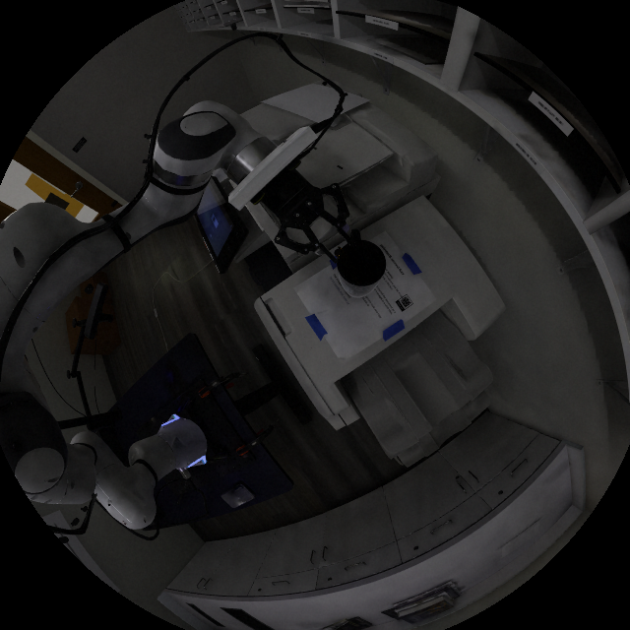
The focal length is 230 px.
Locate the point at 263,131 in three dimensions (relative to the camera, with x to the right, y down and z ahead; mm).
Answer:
(-139, -495, 487)

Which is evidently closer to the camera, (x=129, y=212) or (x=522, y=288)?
(x=129, y=212)

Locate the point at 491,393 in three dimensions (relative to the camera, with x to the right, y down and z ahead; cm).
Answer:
(110.0, 48.7, 111.4)

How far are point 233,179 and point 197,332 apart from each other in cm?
160.8

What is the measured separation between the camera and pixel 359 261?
49.2 cm

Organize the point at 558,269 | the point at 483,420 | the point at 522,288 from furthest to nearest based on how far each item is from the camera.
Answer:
1. the point at 483,420
2. the point at 522,288
3. the point at 558,269

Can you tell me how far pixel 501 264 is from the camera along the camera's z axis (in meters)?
0.62

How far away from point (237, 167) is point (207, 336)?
1583 millimetres

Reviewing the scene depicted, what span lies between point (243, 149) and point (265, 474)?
805mm

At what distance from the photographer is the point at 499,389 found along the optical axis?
39.56 inches

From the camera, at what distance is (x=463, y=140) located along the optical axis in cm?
44.9

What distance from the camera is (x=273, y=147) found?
0.28 meters

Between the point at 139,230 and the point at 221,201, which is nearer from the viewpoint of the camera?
the point at 139,230

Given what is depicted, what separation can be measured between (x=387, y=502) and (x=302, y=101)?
1913 mm

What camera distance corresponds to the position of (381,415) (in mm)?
549

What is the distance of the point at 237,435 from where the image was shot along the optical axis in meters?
0.62

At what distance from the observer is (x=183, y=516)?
0.60 m
